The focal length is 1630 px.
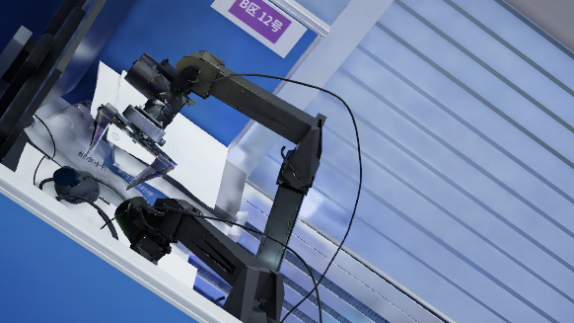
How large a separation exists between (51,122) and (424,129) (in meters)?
0.773

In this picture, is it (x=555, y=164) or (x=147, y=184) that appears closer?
(x=147, y=184)

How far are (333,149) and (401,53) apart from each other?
0.257 metres

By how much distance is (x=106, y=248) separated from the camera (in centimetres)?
208.6

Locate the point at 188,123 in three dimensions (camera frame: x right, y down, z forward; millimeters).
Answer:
(-201, -77, 3339)

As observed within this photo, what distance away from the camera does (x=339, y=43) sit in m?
3.314

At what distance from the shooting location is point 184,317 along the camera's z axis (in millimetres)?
2123

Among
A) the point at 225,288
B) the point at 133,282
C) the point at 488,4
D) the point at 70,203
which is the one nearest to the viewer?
the point at 133,282

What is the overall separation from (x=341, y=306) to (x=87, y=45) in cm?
84.4

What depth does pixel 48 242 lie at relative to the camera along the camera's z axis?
6.853 ft

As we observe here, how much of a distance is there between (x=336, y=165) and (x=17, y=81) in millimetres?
1041

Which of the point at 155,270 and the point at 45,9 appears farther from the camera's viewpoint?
the point at 45,9

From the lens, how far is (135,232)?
267.4cm

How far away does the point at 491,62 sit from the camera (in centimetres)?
331.4

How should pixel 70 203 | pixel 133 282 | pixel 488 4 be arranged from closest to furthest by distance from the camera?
pixel 133 282
pixel 70 203
pixel 488 4

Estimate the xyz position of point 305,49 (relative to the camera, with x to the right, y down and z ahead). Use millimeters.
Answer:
(37, -223, 3273)

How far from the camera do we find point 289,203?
9.453ft

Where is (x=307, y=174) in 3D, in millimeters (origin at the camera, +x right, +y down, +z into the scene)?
(35, 22, 2834)

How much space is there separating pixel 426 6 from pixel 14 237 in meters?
1.400

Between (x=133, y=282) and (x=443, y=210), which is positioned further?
(x=443, y=210)

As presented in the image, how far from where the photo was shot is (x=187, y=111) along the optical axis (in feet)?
10.984

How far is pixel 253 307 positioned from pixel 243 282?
2.40 inches

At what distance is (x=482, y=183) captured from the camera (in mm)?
3432
